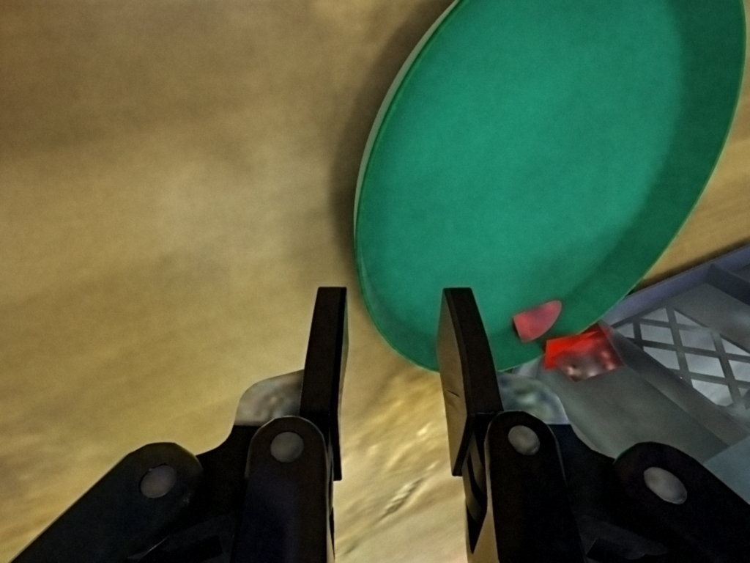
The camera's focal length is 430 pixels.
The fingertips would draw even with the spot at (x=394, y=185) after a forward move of 7 centimeters.
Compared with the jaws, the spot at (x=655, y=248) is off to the right.
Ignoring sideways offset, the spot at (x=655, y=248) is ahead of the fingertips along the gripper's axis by 11 centimeters.
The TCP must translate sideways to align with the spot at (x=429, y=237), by 2 centimeters to the right.
